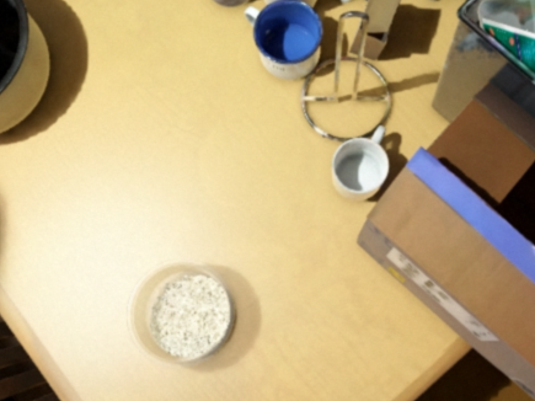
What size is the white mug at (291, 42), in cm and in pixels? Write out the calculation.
Real size: about 12.1 cm
Opposite edges: (276, 0), (304, 76)
Apparent size = sqrt((304 - 276)^2 + (76 - 0)^2) = 81 px
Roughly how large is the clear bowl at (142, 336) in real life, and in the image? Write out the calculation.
Real size: about 13.8 cm
Opposite edges: (180, 258), (180, 369)
Apparent size = 369 - 258 = 111 px
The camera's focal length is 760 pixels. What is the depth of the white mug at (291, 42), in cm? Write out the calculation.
Depth = focal length * real size / apparent size = 760 * 12.1 / 81 = 113.5 cm
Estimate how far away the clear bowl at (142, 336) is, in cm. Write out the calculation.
Depth = focal length * real size / apparent size = 760 * 13.8 / 111 = 94.5 cm
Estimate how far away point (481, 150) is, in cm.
85.0
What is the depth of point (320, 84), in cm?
114.4
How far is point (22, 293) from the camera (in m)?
1.052
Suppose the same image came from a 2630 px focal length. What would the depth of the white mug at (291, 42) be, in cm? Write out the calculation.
Depth = focal length * real size / apparent size = 2630 * 12.1 / 81 = 392.9 cm
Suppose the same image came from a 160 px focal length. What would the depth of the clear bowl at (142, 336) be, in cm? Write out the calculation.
Depth = focal length * real size / apparent size = 160 * 13.8 / 111 = 19.9 cm
